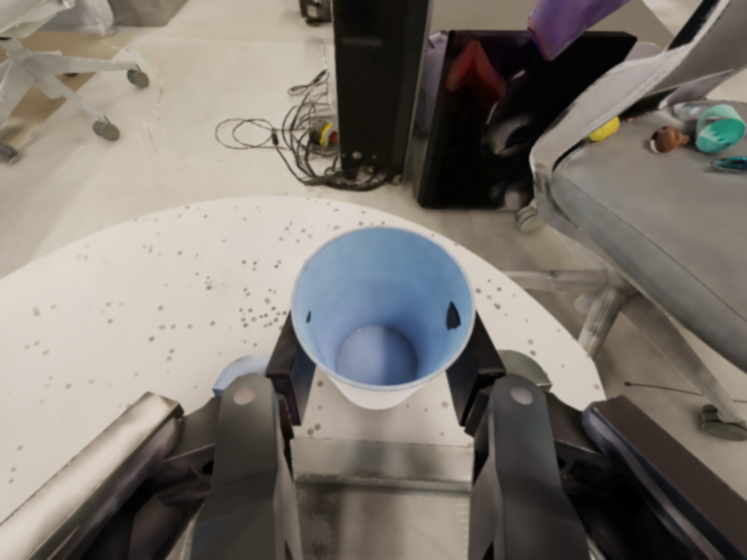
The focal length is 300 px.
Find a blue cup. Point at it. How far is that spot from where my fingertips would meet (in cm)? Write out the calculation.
Where the fingertips would meet: at (379, 313), depth ≈ 11.1 cm
Blue cup: at (357, 279), depth ≈ 11.1 cm
Forward = object depth - fingertip depth = 11.1 - 11.1 = 0.0 cm
Right of the fingertips ≈ -0.8 cm
Down from the fingertips ≈ -1.2 cm
Distance = √(forward² + right² + down²) = √(0.0² + (-0.8)² + (-1.2)²) = 1.4 cm
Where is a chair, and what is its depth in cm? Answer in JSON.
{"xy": [37, 69], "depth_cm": 107.3}
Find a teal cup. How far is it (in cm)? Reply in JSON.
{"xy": [715, 131], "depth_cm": 47.7}
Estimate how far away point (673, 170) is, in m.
0.440
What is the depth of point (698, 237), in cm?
37.3
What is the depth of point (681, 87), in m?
0.569
